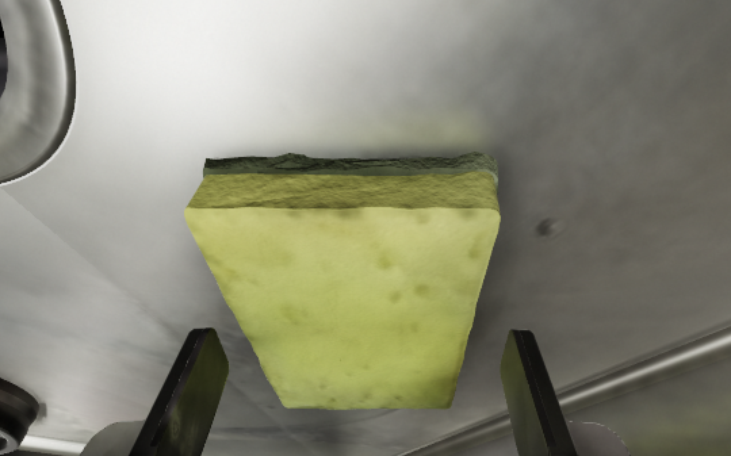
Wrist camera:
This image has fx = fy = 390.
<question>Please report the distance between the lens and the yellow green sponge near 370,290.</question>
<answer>I'd say 102 millimeters.</answer>
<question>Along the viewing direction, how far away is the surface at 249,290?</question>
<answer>Estimated at 105 millimeters.</answer>
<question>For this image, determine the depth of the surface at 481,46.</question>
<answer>Maybe 76 millimeters.</answer>
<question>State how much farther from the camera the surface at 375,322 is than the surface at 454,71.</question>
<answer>Looks like 33 millimeters.</answer>
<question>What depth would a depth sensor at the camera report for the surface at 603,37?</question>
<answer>About 73 millimeters from the camera.</answer>
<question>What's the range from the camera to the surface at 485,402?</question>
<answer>Estimated at 192 millimeters.</answer>
